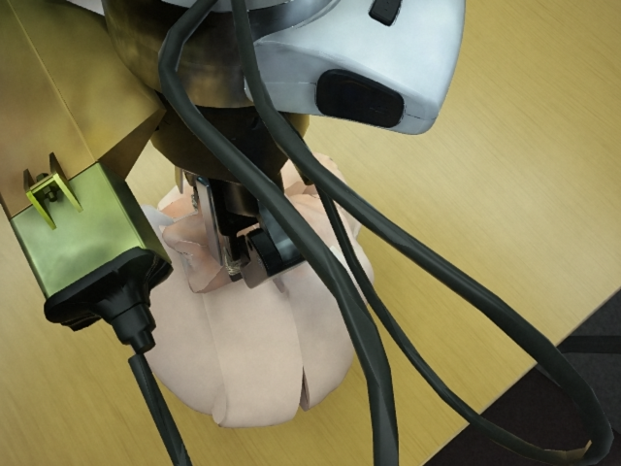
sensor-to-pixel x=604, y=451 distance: 16 cm.
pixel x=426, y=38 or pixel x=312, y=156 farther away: Pixel x=426, y=38.
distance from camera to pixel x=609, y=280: 60 cm.
